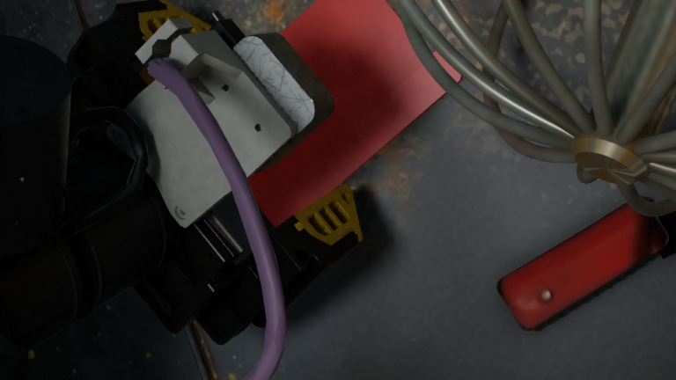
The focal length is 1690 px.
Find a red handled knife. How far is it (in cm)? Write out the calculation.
Location: (545, 274)
Edge pixels: (576, 233), (605, 285)
Size in the image = √((605 − 576)² + (285 − 233)²) = 60 px
True size ≈ 2.6 cm
Distance from the camera = focal length × true size / size in the image = 1690 × 2.6 / 60 = 73.2 cm
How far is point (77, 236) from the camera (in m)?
0.65
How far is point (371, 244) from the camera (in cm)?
78.1
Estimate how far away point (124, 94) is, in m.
0.68
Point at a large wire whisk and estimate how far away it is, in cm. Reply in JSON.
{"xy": [636, 84], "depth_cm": 57.8}
